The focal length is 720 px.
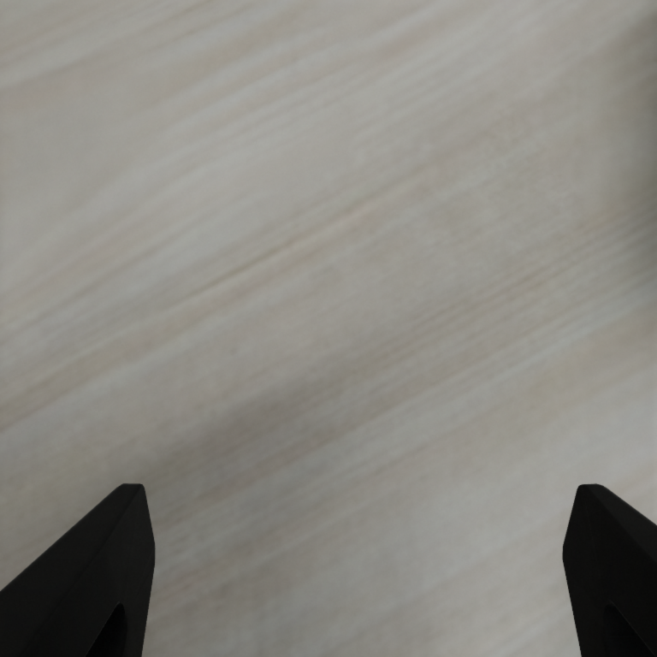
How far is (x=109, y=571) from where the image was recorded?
0.264 feet

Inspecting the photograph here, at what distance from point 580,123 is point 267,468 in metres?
0.112

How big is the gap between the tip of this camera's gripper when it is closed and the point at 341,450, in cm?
7.0

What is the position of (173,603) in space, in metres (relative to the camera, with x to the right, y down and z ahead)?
(-0.036, 0.063, 0.166)

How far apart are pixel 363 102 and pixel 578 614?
0.125 meters

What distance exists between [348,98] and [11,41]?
0.084m

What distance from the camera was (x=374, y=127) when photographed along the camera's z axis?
0.572 feet

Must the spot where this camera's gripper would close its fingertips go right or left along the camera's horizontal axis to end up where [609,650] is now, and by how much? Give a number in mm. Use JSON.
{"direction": "right", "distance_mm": 29}

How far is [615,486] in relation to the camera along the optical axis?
168mm

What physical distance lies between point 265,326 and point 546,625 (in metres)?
0.095

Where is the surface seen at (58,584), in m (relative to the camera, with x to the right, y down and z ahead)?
(-0.026, 0.025, 0.070)

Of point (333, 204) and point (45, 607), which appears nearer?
point (45, 607)

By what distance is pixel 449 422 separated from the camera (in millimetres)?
169

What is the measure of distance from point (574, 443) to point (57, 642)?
0.131 metres

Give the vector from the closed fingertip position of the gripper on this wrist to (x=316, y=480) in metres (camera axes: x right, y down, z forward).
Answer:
(-0.007, 0.010, 0.069)

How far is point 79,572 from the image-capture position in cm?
7.2

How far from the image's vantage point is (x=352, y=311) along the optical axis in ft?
0.561

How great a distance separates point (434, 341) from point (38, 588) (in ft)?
0.382

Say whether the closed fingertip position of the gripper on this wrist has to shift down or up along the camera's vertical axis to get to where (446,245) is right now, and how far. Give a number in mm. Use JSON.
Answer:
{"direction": "up", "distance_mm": 46}

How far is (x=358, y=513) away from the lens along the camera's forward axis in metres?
0.167

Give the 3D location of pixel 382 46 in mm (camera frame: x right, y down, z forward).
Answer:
(13, -69, 176)

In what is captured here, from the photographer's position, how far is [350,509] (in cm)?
16.7

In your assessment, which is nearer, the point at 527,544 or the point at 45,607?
the point at 45,607

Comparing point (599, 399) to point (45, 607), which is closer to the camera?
point (45, 607)

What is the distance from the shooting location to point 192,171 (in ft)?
0.569
